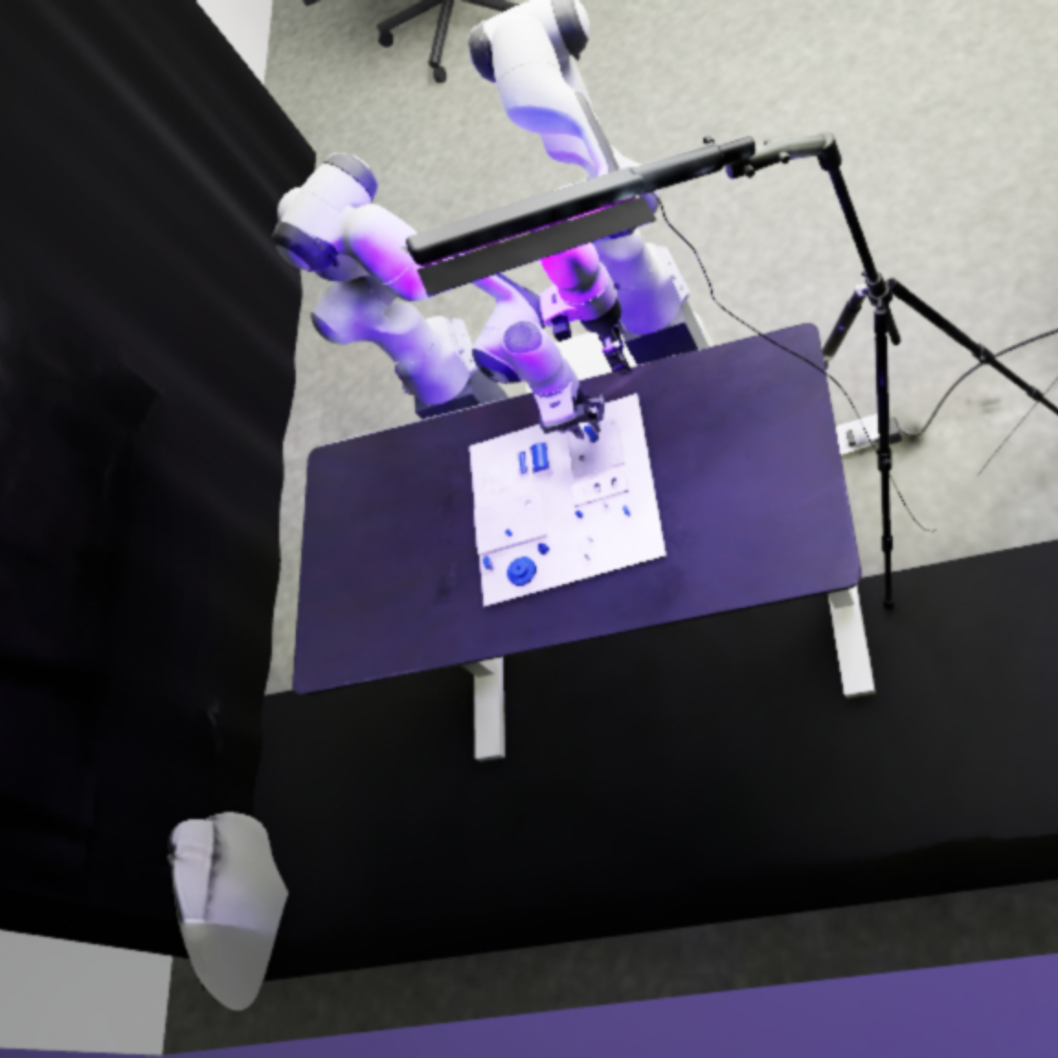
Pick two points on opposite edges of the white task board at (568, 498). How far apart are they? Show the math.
Actual size ≈ 38.1 cm
Opposite edges: (476, 524), (651, 475)
Apparent size = sqrt((651 - 476)^2 + (524 - 475)^2) = 182 px
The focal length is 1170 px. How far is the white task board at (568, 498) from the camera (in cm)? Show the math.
Depth = focal length * actual size / apparent size = 1170 * 38.1 / 182 = 244.9 cm
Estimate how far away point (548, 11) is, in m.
2.01
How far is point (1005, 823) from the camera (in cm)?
256.5
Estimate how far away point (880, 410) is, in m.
2.41
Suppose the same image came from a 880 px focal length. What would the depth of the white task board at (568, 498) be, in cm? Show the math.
Depth = focal length * actual size / apparent size = 880 * 38.1 / 182 = 184.2 cm
